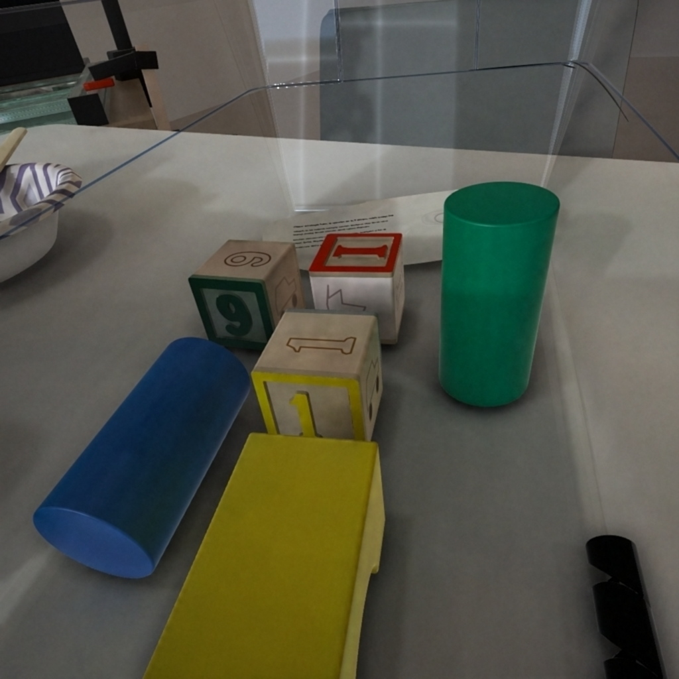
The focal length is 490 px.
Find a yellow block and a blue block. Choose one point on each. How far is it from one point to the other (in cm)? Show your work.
Yellow block: at (279, 601), depth ≈ 8.1 cm
Blue block: at (122, 469), depth ≈ 11.0 cm
Difference in the image plane ≈ 4.1 cm
Depth difference = 11.0 - 8.1 = 2.9 cm
Straight-line distance = √(difference in the image plane² + depth difference²) = √(4.1² + 2.9²) = 5.0 cm
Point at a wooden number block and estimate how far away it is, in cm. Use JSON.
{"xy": [238, 286], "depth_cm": 17.0}
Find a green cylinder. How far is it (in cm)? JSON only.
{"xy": [516, 235], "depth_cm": 11.6}
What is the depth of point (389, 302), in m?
0.169
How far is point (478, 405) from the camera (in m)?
0.150
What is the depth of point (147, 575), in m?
0.114
